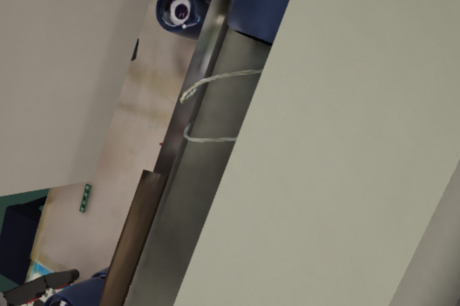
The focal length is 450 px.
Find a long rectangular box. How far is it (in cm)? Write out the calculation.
Location: (321, 161)
Endpoints: (242, 123), (441, 199)
Apparent size = √((441 − 242)² + (199 − 123)²) = 213 px
Physical size ≈ 15.4 cm
Depth = focal length × physical size / apparent size = 450 × 15.4 / 213 = 32.5 cm
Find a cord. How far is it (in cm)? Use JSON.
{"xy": [184, 96], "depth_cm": 46.7}
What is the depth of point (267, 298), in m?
0.353
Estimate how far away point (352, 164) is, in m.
0.324
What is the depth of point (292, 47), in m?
0.334
